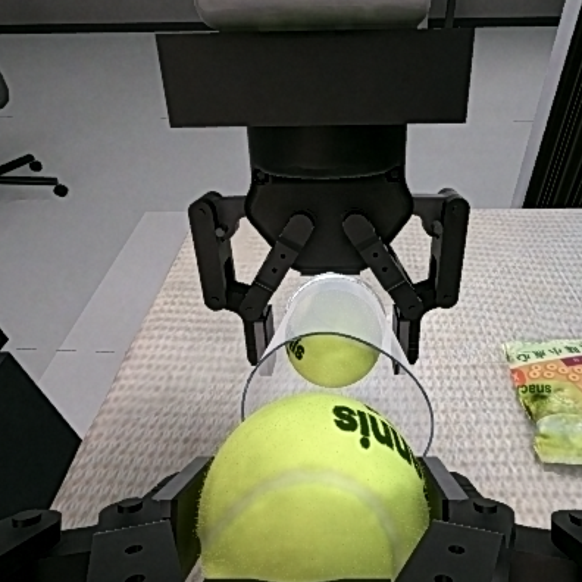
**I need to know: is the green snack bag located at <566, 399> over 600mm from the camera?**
no

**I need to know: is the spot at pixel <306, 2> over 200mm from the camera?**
no

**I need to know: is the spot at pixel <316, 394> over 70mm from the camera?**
yes

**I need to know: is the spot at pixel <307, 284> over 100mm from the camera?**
yes

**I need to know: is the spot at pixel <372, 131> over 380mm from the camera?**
no

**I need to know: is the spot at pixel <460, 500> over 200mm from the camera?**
no

